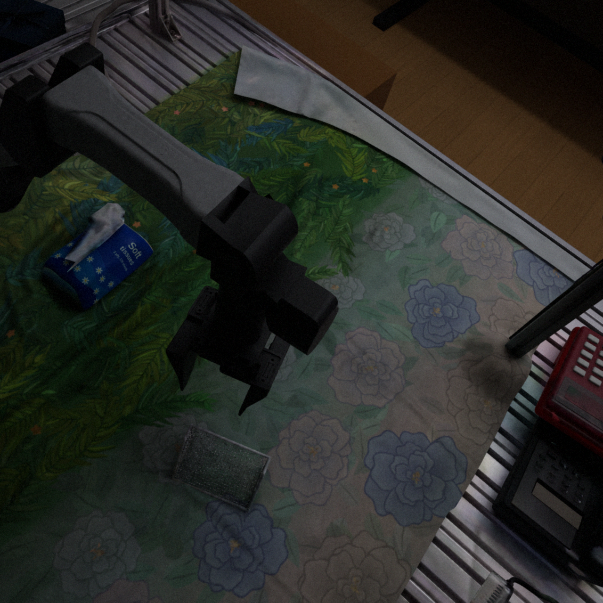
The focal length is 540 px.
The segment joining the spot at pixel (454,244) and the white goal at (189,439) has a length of 23 inches.
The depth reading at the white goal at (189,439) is 28 inches.
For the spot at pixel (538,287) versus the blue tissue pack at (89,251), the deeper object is the spot at pixel (538,287).
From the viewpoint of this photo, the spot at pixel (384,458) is 31 inches away.
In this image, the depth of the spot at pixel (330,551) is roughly 28 inches.
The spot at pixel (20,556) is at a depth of 25 inches.
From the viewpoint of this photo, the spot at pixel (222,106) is 42 inches away.
